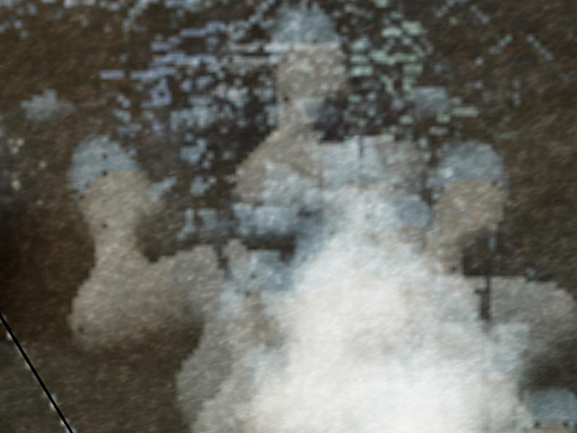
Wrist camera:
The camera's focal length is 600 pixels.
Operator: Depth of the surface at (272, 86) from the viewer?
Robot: The surface at (272, 86) is at a depth of 16.6 cm.
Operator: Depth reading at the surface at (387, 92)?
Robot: Looking through the camera, the surface at (387, 92) is about 16.7 cm away.
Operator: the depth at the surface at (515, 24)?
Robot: The surface at (515, 24) appears at a camera distance of 16.0 cm.
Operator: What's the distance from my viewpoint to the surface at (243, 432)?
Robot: The image puts the surface at (243, 432) at a depth of 20.6 cm.
